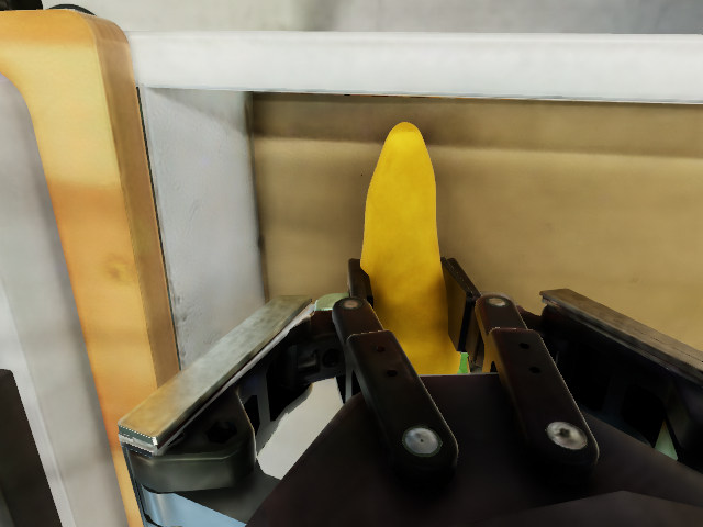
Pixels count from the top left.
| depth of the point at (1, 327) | 0.108 m |
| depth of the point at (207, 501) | 0.075 m |
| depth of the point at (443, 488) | 0.070 m |
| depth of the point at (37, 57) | 0.096 m |
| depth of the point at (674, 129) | 0.151 m |
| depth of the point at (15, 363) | 0.112 m |
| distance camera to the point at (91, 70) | 0.095 m |
